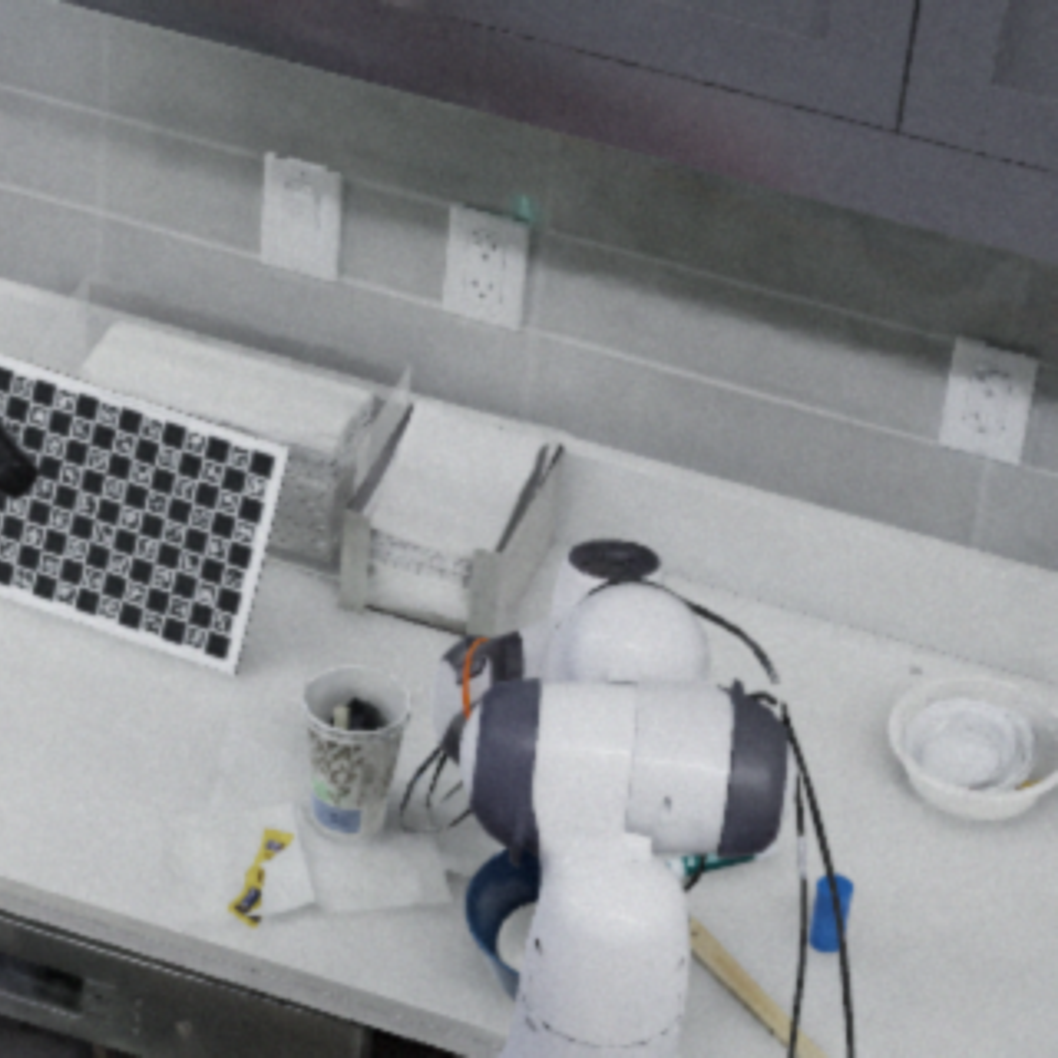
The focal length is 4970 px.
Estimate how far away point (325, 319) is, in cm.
435.2
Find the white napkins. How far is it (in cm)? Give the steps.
Position in the image: (216, 848)
Opposite edges: (168, 869), (435, 848)
Size in the image = √((435 - 168)² + (869 - 848)²) = 268 px
True size ≈ 22.0 cm
Distance from the camera = focal length · true size / size in the image = 4970 · 22.0 / 268 = 408.0 cm
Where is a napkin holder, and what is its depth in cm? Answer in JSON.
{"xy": [533, 530], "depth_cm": 427.9}
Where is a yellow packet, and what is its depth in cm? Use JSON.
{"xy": [246, 904], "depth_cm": 399.3}
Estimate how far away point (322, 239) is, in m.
4.293
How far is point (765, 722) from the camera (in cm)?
324.2
